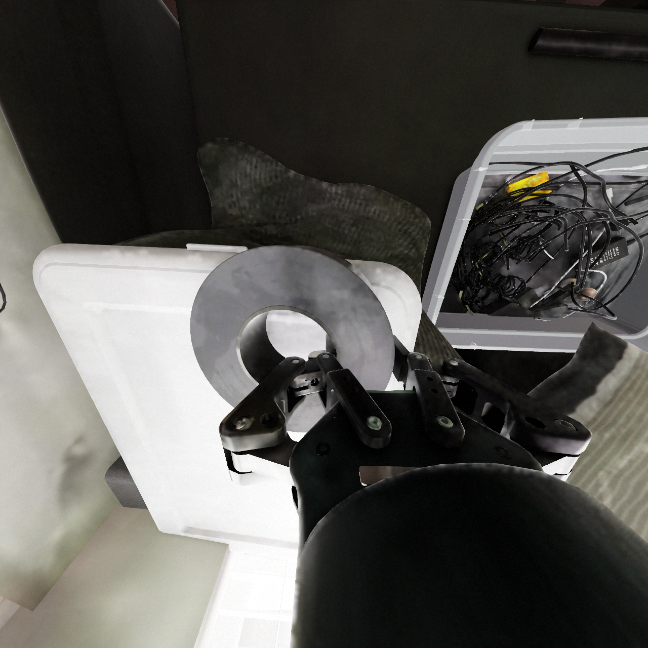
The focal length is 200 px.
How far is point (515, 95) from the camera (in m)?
0.384
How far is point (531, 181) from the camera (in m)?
0.423
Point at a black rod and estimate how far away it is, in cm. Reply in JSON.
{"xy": [639, 47], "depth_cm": 33.7}
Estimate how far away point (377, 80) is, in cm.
38.4
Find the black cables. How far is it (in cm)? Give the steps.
Position in the image: (595, 255)
Opposite edges: (543, 162), (543, 320)
Apparent size = 320 - 162 = 158 px
Actual size ≈ 37.3 cm
Depth = focal length * actual size / apparent size = 200 * 37.3 / 158 = 47.2 cm
